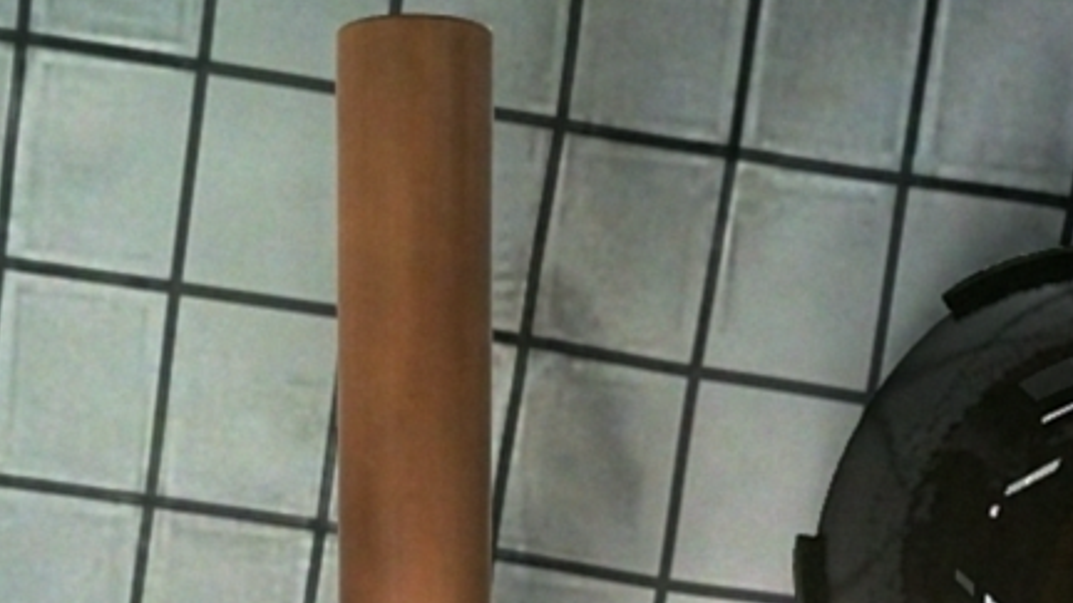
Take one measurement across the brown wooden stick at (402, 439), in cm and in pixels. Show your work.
Actual span ≈ 2.5 cm
Opposite edges: (337, 439), (491, 439)
Apparent span = 491 - 337 = 154 px
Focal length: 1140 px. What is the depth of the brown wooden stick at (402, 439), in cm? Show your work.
Distance from the camera = focal length * actual span / apparent span = 1140 * 2.5 / 154 = 18.5 cm
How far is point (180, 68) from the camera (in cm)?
24.2
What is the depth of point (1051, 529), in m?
0.209
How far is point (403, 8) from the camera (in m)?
0.241
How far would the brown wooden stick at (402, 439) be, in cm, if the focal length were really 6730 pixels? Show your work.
Distance from the camera = focal length * actual span / apparent span = 6730 * 2.5 / 154 = 109.3 cm
